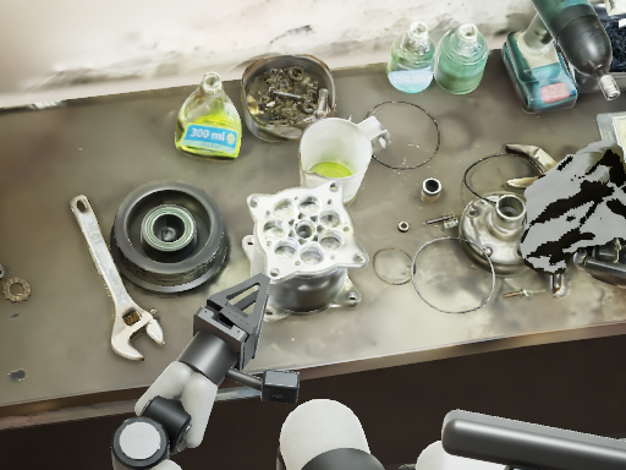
Question: What's the range from the camera to the cordless drill near (591, 42)?
Answer: 2.4 meters.

Question: Depth estimate for the spot at (215, 236), please.
Answer: 2.4 meters.

Question: Estimate the distance from the camera to the pliers near (537, 154).
Answer: 2.6 meters.

Question: Is the spot at (62, 436) nearer the camera than the black pulley near (144, 241) is? Return a boolean.
Answer: False

